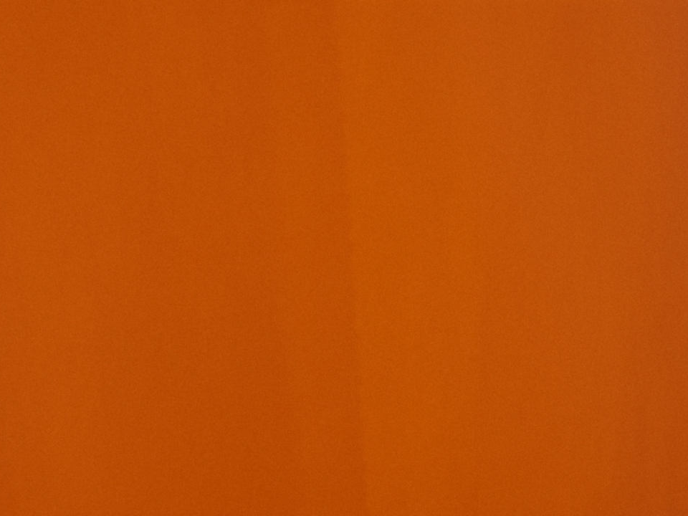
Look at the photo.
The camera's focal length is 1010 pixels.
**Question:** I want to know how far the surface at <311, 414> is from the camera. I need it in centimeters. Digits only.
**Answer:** 3

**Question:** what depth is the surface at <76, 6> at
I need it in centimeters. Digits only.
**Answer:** 3

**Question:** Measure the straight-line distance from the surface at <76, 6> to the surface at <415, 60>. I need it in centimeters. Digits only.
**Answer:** 1

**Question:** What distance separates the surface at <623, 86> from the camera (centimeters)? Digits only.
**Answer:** 3

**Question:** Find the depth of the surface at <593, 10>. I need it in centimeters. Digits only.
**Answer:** 3

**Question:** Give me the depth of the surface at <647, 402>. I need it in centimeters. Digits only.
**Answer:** 3

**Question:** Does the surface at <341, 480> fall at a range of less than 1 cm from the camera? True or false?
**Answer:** False

